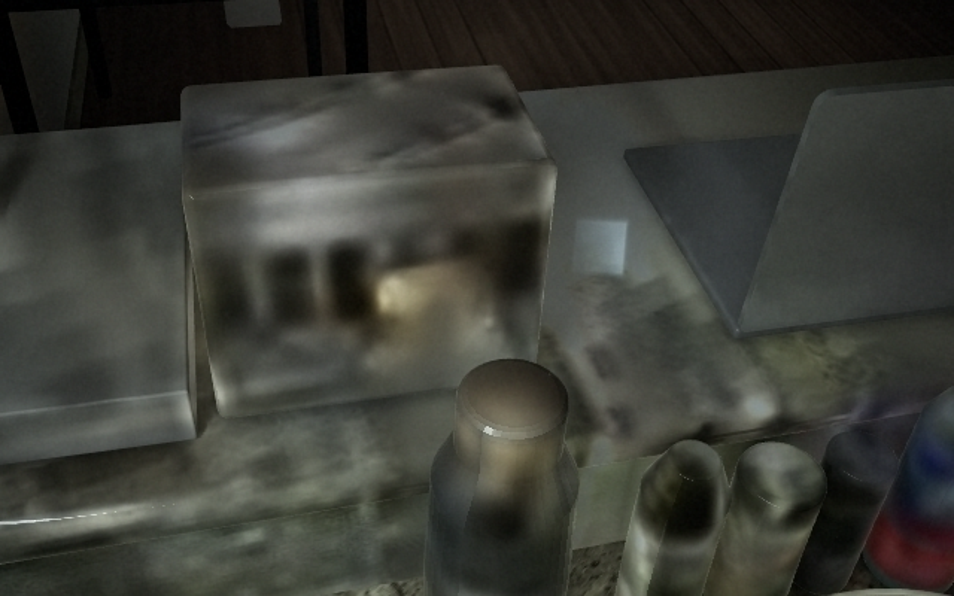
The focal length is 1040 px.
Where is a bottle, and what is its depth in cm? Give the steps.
Position in the image: (519, 553)
Edges: (428, 512), (575, 524)
Size in the image = √((575 - 428)² + (524 - 512)²) = 147 px
Physical size ≈ 7.2 cm
Depth = focal length · physical size / size in the image = 1040 · 7.2 / 147 = 50.9 cm
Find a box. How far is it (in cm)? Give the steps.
Position in the image: (388, 270)
Edges: (190, 253), (551, 226)
Size in the image = √((551 - 190)² + (253 - 226)²) = 362 px
Physical size ≈ 18.8 cm
Depth = focal length · physical size / size in the image = 1040 · 18.8 / 362 = 54.0 cm
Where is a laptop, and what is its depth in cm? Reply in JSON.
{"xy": [866, 255], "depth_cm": 62.1}
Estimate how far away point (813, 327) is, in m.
0.68
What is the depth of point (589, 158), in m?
0.83
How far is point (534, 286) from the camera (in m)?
0.58
